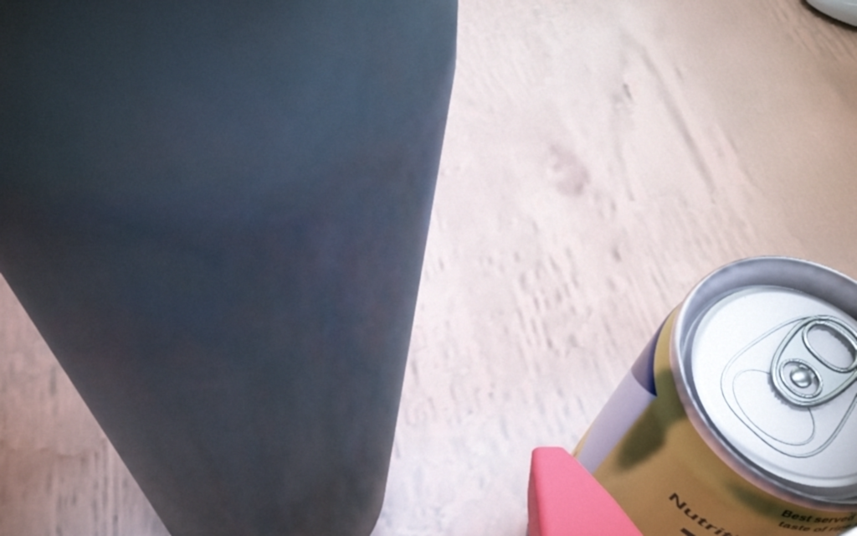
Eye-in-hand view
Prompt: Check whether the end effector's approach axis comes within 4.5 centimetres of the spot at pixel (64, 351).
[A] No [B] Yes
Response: [A] No

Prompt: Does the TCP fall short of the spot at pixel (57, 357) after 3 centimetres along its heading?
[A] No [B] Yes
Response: [A] No

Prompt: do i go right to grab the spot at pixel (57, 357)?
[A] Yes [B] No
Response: [B] No

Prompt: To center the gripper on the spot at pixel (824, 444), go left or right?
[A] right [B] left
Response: [A] right

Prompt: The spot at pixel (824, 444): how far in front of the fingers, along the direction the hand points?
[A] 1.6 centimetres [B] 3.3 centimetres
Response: [A] 1.6 centimetres

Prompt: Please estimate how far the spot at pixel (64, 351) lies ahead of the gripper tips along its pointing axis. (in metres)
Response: 0.011 metres

